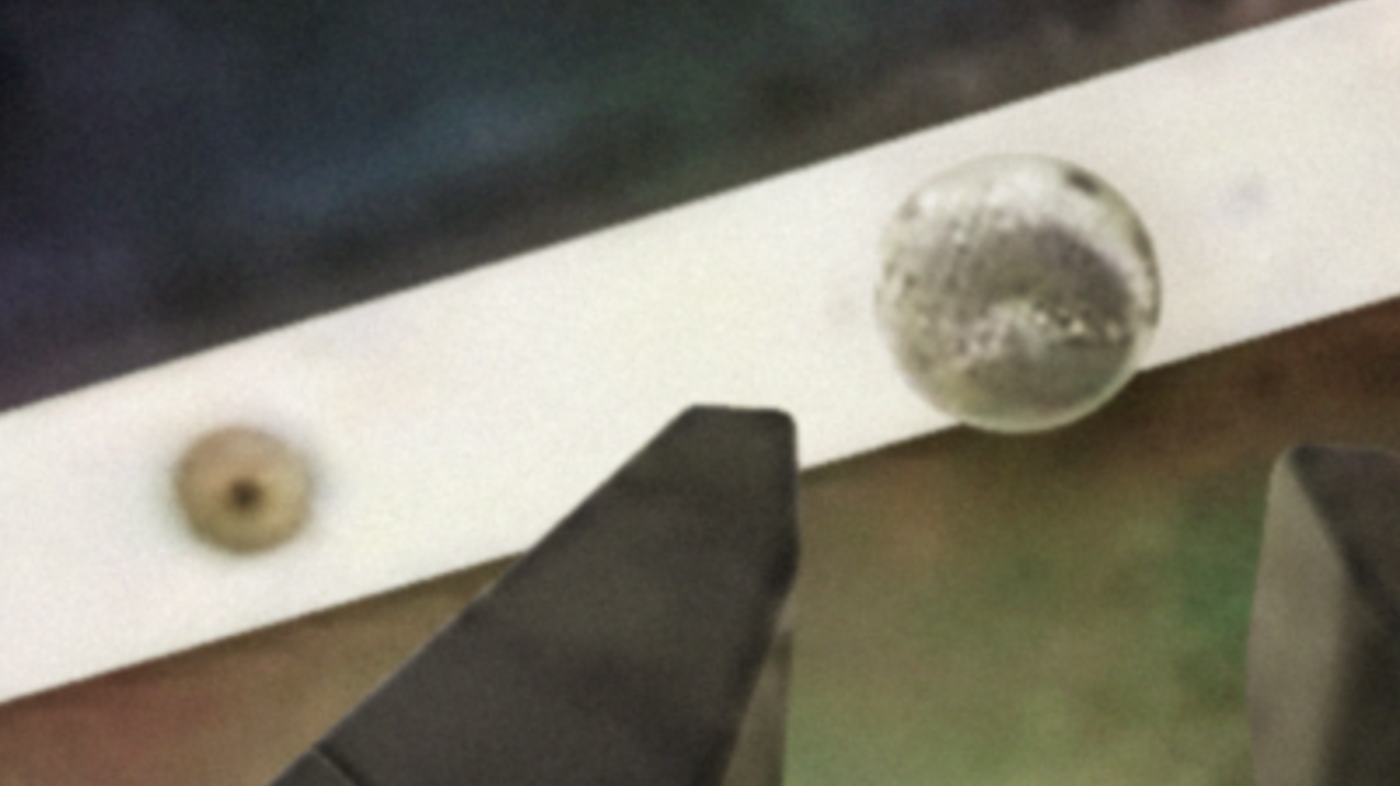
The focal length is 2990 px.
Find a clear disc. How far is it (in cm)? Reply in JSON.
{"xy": [996, 337], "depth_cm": 15.7}
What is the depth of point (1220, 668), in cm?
17.3
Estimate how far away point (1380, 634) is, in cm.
9.2
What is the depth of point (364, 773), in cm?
7.6
